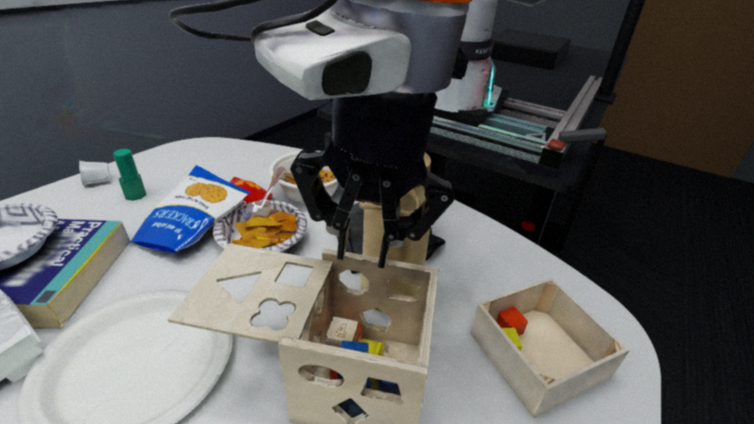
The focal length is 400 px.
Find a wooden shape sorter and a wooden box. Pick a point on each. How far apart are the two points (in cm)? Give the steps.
Wooden shape sorter: pixel (212, 300), depth ≈ 42.1 cm
Wooden box: pixel (576, 341), depth ≈ 55.4 cm
Offset across the image ≈ 45.3 cm
Depth offset = 55.4 − 42.1 = 13.3 cm
Straight-line distance = √(offset across the image² + depth offset²) = √(45.3² + 13.3²) = 47.2 cm
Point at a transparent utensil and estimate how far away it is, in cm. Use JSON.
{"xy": [258, 206], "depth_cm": 72.6}
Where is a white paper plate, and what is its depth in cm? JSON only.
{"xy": [76, 398], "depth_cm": 45.6}
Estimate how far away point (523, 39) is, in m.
1.422
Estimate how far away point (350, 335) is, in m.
0.443
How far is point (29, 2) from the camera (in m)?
1.466
